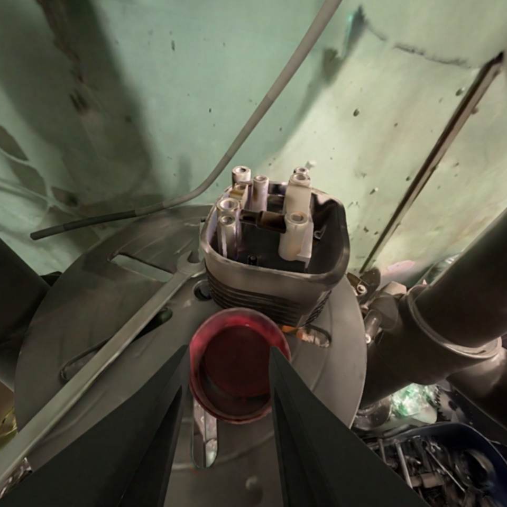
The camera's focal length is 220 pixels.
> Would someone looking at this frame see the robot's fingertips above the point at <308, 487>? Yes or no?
Yes
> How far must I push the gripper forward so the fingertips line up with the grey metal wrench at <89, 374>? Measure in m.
Around 0.033 meters
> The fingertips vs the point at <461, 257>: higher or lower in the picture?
Lower
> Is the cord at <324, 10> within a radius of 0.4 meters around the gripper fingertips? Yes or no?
Yes
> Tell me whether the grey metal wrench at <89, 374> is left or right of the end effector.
Left
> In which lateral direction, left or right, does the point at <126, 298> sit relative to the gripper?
Left
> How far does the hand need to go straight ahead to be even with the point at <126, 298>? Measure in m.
Around 0.091 meters
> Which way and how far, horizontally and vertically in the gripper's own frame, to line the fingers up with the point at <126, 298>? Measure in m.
0.096 meters left and 0.030 meters down
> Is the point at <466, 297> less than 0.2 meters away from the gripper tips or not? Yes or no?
No
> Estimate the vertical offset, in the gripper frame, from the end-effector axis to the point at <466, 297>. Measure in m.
0.052 meters down
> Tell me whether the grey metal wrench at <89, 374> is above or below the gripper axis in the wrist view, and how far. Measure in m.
0.050 meters down
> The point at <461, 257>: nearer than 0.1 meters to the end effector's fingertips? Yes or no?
No
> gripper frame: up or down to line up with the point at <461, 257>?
Down
